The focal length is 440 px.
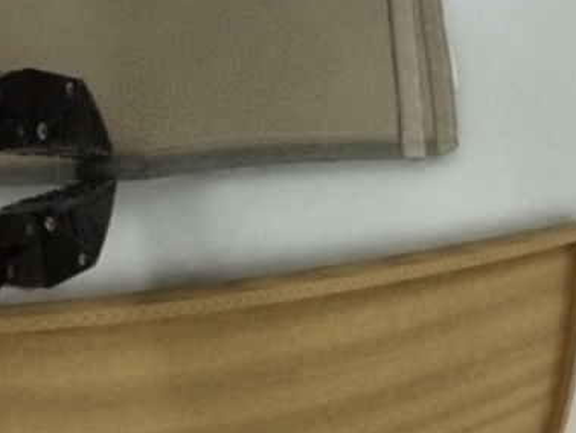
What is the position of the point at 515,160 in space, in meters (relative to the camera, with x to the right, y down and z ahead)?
(0.159, -0.038, 0.274)

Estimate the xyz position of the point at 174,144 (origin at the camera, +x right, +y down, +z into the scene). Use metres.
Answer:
(-0.056, -0.036, 0.209)

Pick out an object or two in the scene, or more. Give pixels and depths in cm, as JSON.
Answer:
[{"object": "wooden tray wall", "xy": [99, 313], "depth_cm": 20.4}]

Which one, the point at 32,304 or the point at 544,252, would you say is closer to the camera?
the point at 32,304

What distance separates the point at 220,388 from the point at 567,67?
0.336 m

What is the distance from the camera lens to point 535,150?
0.909ft

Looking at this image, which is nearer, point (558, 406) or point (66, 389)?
point (66, 389)

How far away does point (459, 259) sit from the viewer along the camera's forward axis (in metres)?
0.245

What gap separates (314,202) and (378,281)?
0.057m

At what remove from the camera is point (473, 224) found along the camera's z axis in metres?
0.272

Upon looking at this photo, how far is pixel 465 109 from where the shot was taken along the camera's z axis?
10.22 inches

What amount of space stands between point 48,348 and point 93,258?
105 millimetres

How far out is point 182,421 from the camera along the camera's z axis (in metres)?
0.240

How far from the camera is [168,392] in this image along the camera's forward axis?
236 mm

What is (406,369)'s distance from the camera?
0.880ft

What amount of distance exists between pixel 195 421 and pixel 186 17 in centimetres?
23.3

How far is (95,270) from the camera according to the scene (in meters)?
0.225

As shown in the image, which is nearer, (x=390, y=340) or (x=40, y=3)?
(x=40, y=3)
